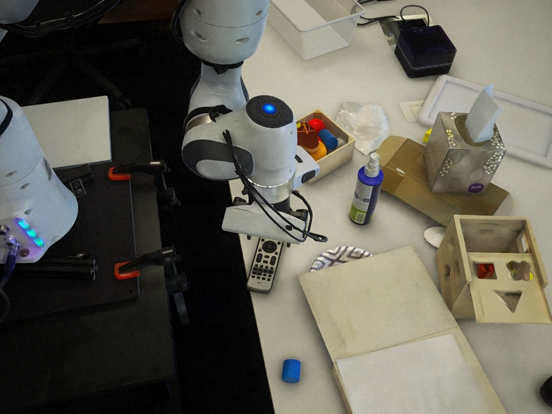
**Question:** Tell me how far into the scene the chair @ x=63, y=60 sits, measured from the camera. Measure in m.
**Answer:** 2.5m.

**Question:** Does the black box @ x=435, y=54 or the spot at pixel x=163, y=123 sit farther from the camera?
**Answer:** The spot at pixel x=163, y=123.

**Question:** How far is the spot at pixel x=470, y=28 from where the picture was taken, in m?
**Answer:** 1.6m.

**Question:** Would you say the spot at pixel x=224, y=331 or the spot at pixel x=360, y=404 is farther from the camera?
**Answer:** The spot at pixel x=224, y=331.

